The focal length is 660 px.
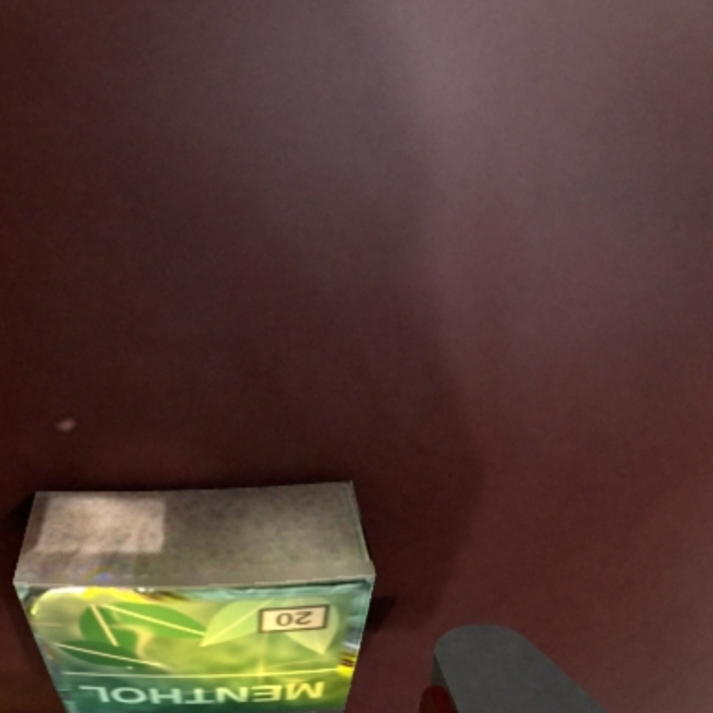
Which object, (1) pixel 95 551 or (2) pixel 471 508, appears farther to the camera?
(2) pixel 471 508

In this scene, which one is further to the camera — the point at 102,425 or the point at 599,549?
the point at 599,549

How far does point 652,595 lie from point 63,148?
0.19 metres

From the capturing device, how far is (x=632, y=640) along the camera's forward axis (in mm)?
193

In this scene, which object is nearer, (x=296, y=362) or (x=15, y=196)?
(x=15, y=196)

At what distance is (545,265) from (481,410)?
0.03 m

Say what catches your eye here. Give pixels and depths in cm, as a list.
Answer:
- green cigarette pack [150, 654]: 11.1 cm

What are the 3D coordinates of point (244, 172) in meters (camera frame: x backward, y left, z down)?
(-0.090, 0.015, -0.026)

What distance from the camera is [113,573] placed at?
0.10 m

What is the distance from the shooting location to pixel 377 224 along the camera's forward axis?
98 mm

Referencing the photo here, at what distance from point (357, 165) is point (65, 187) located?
0.139 feet

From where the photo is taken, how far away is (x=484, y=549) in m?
0.15

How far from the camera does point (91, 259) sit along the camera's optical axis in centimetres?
9.2

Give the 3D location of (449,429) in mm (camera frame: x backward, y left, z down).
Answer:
(-124, -18, 14)

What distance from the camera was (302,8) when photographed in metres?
0.08

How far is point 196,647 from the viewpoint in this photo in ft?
0.36

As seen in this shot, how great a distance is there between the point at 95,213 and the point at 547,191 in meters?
0.07

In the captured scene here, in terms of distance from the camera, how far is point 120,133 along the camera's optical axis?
0.272 ft
